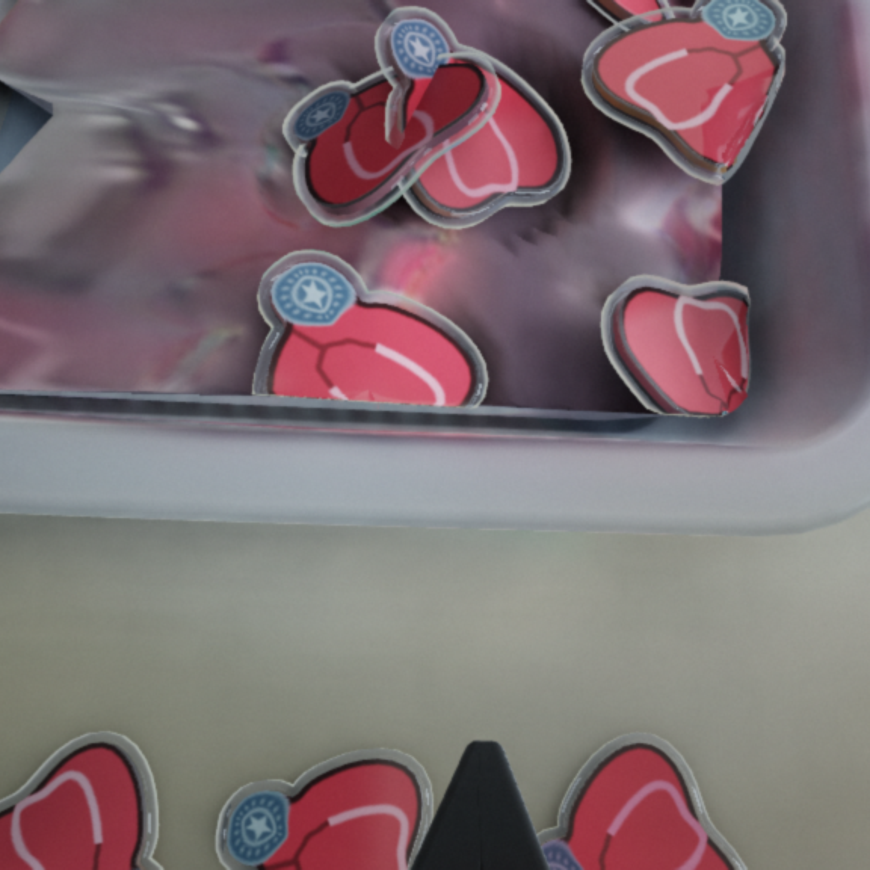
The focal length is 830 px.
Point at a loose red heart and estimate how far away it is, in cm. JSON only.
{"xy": [691, 83], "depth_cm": 20.6}
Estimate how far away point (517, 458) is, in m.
0.16
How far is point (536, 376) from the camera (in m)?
0.20
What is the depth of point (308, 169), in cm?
20.1
